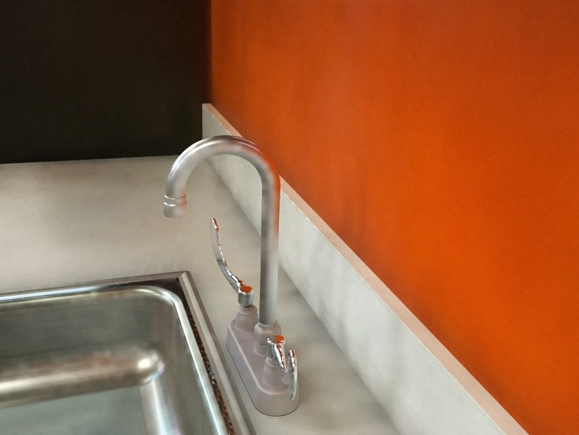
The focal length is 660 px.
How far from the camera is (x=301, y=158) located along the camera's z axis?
32.65 inches

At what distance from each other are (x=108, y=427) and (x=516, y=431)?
480 millimetres

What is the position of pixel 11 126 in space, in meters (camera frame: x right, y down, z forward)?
(-0.512, -0.167, 1.228)

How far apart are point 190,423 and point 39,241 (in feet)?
1.260

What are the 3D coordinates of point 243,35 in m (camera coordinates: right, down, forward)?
(-0.073, -0.289, 1.046)

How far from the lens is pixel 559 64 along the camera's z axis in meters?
0.376

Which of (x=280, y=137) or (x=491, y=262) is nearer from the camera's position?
(x=491, y=262)

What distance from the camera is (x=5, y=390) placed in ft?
2.581

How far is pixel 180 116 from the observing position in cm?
131.6

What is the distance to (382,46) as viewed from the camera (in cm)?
58.9

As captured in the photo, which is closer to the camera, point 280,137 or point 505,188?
point 505,188

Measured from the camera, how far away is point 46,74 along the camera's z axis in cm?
121.3

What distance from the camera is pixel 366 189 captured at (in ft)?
2.128

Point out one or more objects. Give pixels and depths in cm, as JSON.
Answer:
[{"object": "faucet spout", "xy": [270, 257], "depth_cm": 61.3}, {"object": "faucet handle", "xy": [288, 381], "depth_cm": 51.7}]

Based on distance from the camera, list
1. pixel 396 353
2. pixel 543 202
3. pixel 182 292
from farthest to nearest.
pixel 182 292, pixel 396 353, pixel 543 202

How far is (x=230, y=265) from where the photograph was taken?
88.6cm

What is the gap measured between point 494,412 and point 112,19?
102.0 cm

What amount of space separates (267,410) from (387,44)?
34.6 centimetres
